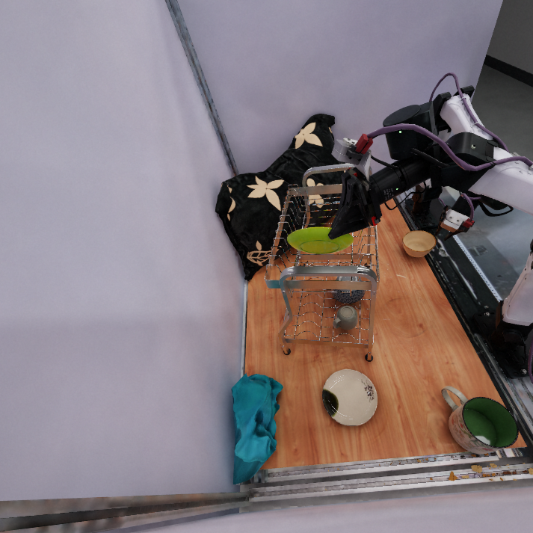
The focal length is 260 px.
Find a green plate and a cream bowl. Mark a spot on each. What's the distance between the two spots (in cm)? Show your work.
Green plate: pixel (303, 244), depth ≈ 58.6 cm
Cream bowl: pixel (418, 247), depth ≈ 101.8 cm
Difference in the image plane ≈ 47.6 cm
Depth difference = 101.8 - 58.6 = 43.2 cm
Total distance = √(difference in the image plane² + depth difference²) = √(47.6² + 43.2²) = 64.3 cm
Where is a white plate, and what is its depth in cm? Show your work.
Location: (344, 399)
Edges: (349, 369), (349, 425)
Apparent size = 425 - 369 = 56 px
Actual size ≈ 15.1 cm
Distance = focal length × actual size / apparent size = 260 × 15.1 / 56 = 70.1 cm
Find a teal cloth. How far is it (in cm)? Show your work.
Location: (254, 449)
Edges: (234, 428), (276, 427)
Apparent size = √((276 - 234)² + (428 - 427)²) = 42 px
Actual size ≈ 11.3 cm
Distance = focal length × actual size / apparent size = 260 × 11.3 / 42 = 70.0 cm
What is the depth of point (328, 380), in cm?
77.5
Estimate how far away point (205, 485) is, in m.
0.563
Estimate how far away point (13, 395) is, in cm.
25.7
